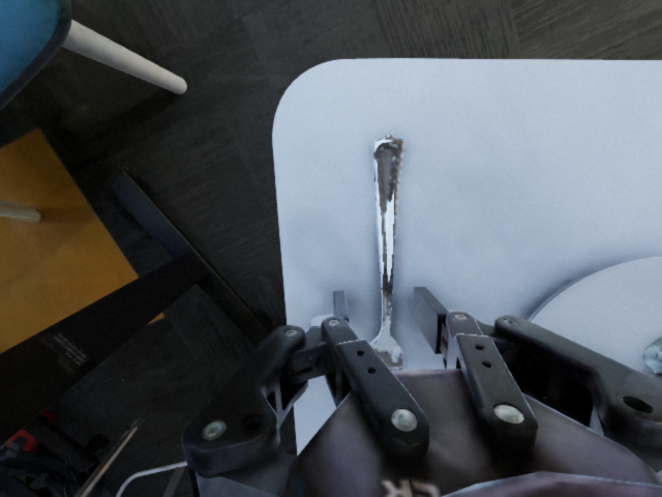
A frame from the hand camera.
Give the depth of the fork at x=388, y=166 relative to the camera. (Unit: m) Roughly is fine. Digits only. 0.15
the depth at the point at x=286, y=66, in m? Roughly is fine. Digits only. 0.69
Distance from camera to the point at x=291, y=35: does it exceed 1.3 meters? No
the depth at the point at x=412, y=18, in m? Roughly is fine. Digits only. 0.66
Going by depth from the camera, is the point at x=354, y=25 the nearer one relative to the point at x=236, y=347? Yes
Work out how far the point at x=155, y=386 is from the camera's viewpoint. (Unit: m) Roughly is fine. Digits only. 0.93
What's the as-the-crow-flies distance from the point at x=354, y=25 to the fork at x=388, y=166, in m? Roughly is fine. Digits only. 0.72
